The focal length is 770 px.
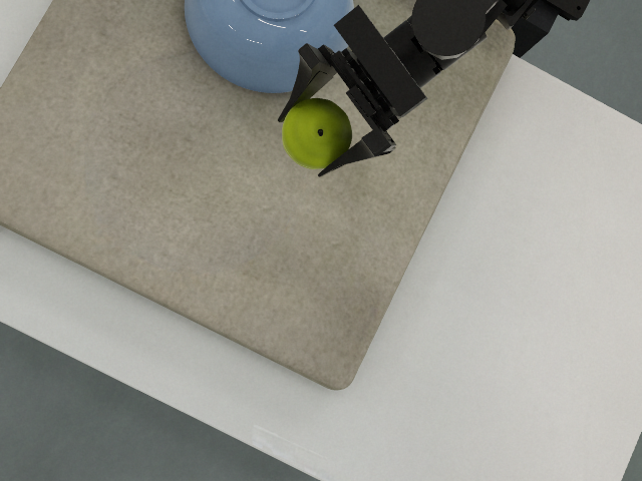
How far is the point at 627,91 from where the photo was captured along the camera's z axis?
185.3 centimetres

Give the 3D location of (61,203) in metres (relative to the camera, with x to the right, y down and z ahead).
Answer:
(-0.287, -0.040, 0.846)

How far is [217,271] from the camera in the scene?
86.2cm

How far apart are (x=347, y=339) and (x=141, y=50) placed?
1.332 ft

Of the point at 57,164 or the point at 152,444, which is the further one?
the point at 152,444

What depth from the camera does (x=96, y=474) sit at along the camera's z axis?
1.588 m

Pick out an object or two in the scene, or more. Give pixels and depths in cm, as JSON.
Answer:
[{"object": "green pear", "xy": [318, 127], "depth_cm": 71.3}]

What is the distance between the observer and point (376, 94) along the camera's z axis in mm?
663

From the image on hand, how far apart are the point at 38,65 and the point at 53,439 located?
0.975m

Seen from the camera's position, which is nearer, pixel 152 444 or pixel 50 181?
pixel 50 181

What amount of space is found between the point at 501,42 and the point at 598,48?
1043 mm

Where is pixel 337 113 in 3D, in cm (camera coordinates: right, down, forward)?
(1.6, -12.2, 73.8)

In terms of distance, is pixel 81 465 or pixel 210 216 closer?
pixel 210 216

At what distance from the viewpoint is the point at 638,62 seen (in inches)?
73.46

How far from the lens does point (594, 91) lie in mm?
1841

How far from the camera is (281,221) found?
0.878 meters

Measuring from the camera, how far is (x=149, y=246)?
854 millimetres

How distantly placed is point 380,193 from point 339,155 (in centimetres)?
16.5
